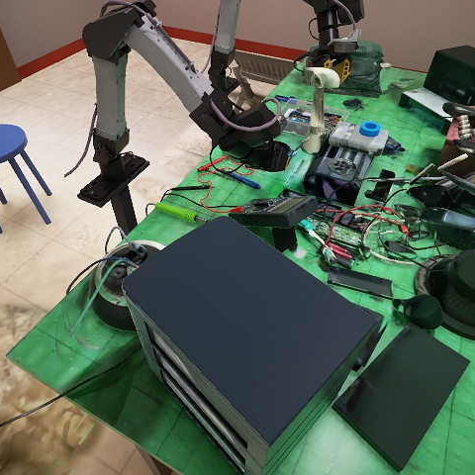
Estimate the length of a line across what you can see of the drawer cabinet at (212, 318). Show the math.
Physical span ≈ 31.3 cm
Opposite edges: (144, 262), (324, 410)
Span in pixels = sqrt((324 - 144)^2 + (410 - 262)^2) = 233 px
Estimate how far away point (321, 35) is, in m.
1.074
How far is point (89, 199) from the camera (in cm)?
95.7
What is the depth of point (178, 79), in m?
0.719
